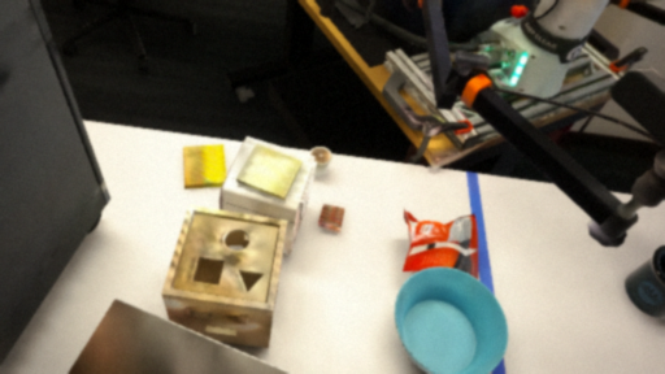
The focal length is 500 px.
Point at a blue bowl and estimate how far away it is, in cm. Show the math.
Position in the image: (472, 335)
Edges: (394, 320), (506, 320)
Size in the image = 506 - 394 = 112 px
Actual size ≈ 17.3 cm
Depth = focal length × actual size / size in the image = 500 × 17.3 / 112 = 77.2 cm
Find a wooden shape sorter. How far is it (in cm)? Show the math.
Position in the image: (261, 251)
Edges: (184, 251), (271, 265)
Size in the image = √((271 - 184)² + (265 - 251)²) = 88 px
Actual size ≈ 11.8 cm
Depth = focal length × actual size / size in the image = 500 × 11.8 / 88 = 67.0 cm
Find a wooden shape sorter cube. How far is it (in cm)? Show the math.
Position in the image: (234, 317)
Edges: (168, 267), (279, 285)
Size in the image = √((279 - 168)² + (285 - 267)²) = 112 px
Actual size ≈ 14.6 cm
Depth = focal length × actual size / size in the image = 500 × 14.6 / 112 = 65.2 cm
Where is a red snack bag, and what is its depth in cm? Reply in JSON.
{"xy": [451, 242], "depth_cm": 82.5}
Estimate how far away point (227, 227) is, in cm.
71.2
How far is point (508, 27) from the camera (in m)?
1.055
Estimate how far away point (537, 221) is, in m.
0.978
